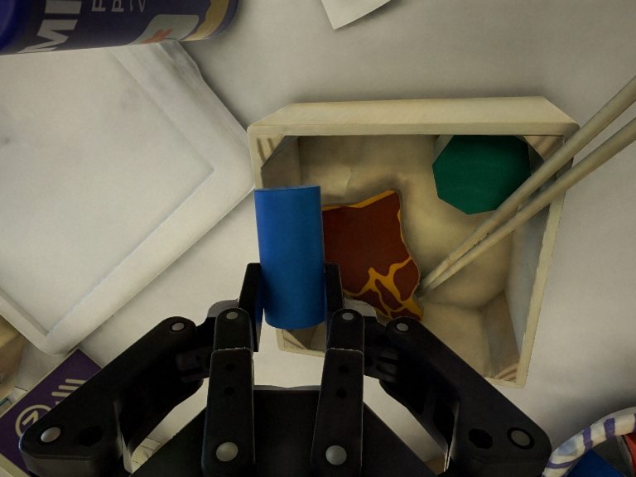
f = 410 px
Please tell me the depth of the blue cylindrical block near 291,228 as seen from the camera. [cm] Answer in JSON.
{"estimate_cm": 17.0}
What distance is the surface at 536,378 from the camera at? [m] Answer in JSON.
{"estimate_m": 0.279}
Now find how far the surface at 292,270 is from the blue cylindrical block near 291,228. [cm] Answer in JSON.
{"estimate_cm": 1.8}
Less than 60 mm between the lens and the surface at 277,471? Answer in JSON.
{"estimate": false}
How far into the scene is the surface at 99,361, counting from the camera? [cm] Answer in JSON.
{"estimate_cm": 40.7}
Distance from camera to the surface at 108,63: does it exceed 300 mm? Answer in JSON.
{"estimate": false}
